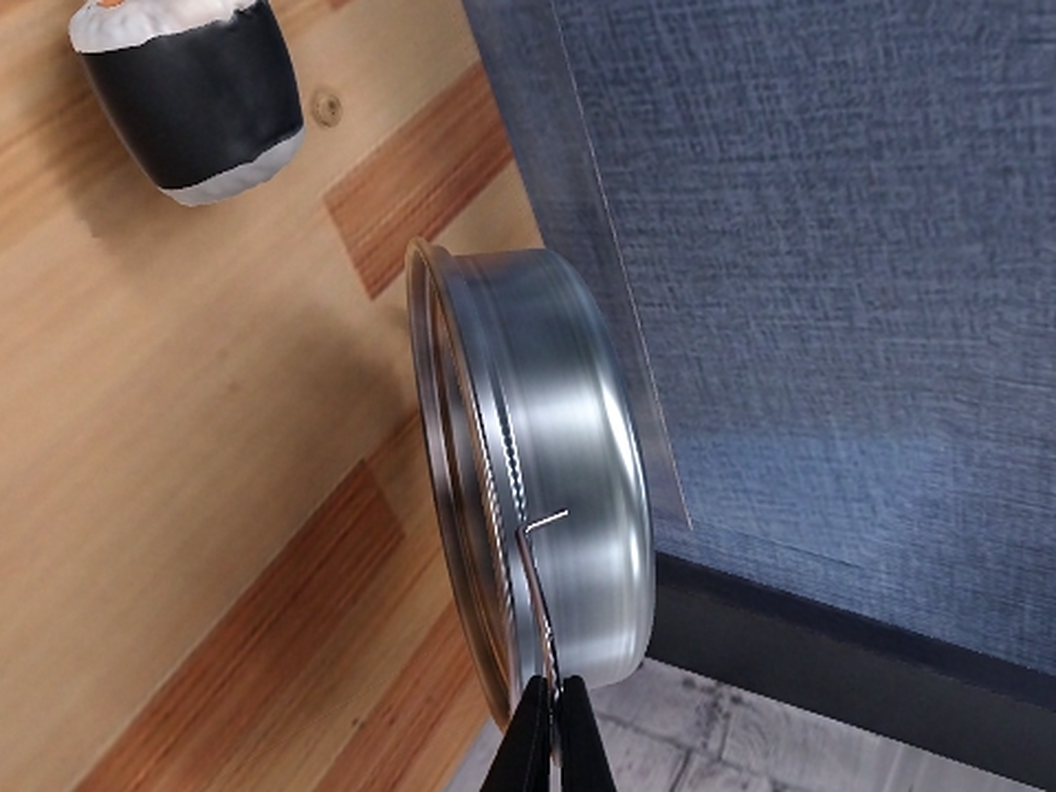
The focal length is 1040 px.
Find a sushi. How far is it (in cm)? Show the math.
Location: (203, 93)
Endpoints: (105, 117), (289, 55)
Apparent size = sqrt((289 - 105)**2 + (117 - 55)**2) = 194 px
Real size ~ 3.2 cm
Depth = focal length * real size / apparent size = 1040 * 3.2 / 194 = 17.2 cm
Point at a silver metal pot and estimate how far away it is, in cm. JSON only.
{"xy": [566, 502], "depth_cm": 16.6}
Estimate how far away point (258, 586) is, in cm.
23.3
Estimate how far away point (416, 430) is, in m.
0.270
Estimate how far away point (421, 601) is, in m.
0.283
